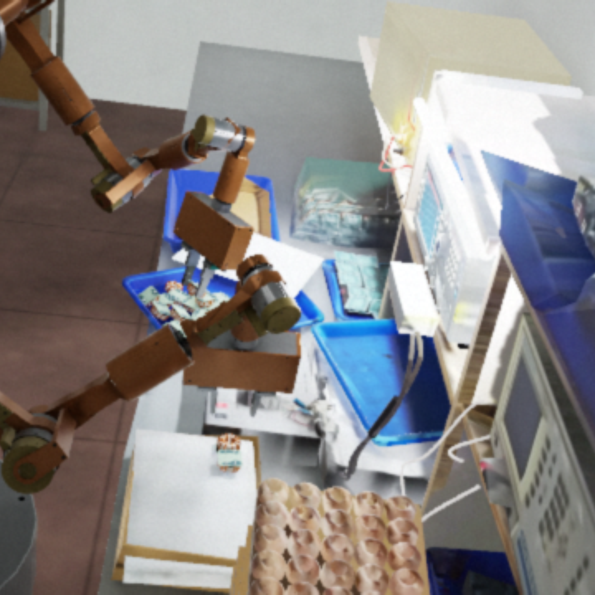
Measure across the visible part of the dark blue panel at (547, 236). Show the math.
Actual size ~ 9.4 cm
Edges: (507, 256), (576, 223)
Size in pixels = sqrt((576 - 507)**2 + (256 - 223)**2) = 76 px
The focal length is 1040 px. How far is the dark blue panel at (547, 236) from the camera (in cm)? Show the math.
Depth = focal length * actual size / size in pixels = 1040 * 9.4 / 76 = 128.6 cm
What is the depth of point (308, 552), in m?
1.02
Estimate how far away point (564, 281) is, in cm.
110.1
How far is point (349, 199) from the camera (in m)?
2.35
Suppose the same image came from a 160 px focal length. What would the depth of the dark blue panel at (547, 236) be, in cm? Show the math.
Depth = focal length * actual size / size in pixels = 160 * 9.4 / 76 = 19.8 cm
